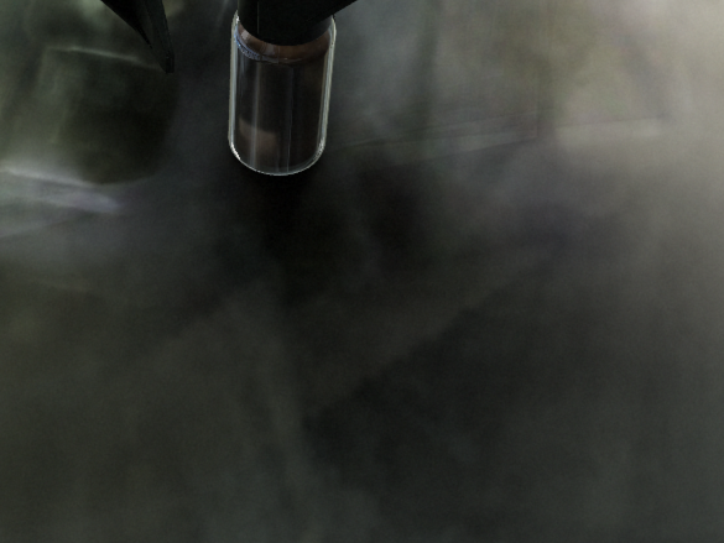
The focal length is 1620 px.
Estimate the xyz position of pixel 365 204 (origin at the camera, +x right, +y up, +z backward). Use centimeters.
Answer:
(0.2, 2.7, -66.4)

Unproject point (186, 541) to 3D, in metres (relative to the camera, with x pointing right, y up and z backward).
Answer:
(-0.060, -0.093, -0.561)

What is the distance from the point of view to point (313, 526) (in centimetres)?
56.9

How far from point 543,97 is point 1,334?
10.21 inches

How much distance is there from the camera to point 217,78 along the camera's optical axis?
70.3cm

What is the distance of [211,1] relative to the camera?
0.733 m

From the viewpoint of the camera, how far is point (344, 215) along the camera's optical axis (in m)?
0.660

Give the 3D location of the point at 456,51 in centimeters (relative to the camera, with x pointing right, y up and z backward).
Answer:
(4.2, 9.9, -72.7)

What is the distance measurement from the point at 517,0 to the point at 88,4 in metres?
0.197

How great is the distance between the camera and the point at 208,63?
2.323ft

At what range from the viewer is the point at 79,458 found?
57.8 cm

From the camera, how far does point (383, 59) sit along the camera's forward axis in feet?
2.359

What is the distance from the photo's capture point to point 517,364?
2.034ft

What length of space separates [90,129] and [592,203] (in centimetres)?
21.2

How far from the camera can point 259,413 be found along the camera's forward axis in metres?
0.596

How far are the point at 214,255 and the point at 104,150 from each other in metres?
0.072
